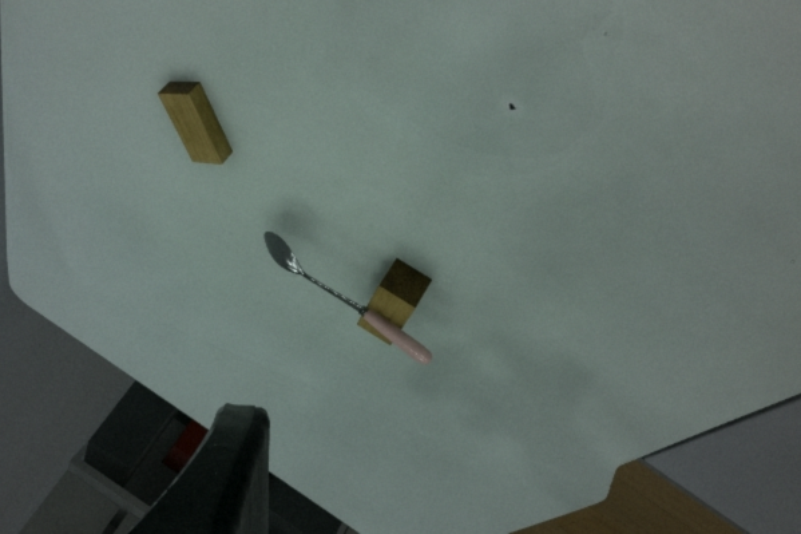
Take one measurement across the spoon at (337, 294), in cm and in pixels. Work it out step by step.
Real span: about 14.2 cm
Edges: (265, 239), (428, 363)
Span in the image = sqrt((428 - 265)^2 + (363 - 239)^2) = 205 px
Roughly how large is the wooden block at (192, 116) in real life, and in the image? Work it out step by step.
Real span: about 6.1 cm
Edges: (175, 81), (216, 164)
Span in the image = sqrt((216 - 175)^2 + (164 - 81)^2) = 93 px
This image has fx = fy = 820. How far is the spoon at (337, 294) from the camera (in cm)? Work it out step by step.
Distance from the camera = focal length * real span / span in the image = 820 * 14.2 / 205 = 56.8 cm
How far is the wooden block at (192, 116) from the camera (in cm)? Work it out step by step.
Distance from the camera = focal length * real span / span in the image = 820 * 6.1 / 93 = 53.8 cm
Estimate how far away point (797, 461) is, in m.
1.26
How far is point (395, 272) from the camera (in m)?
0.55
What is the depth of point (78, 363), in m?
1.65
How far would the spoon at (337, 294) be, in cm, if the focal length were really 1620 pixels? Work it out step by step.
Distance from the camera = focal length * real span / span in the image = 1620 * 14.2 / 205 = 112.2 cm
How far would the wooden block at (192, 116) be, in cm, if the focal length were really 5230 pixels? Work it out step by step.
Distance from the camera = focal length * real span / span in the image = 5230 * 6.1 / 93 = 343.0 cm
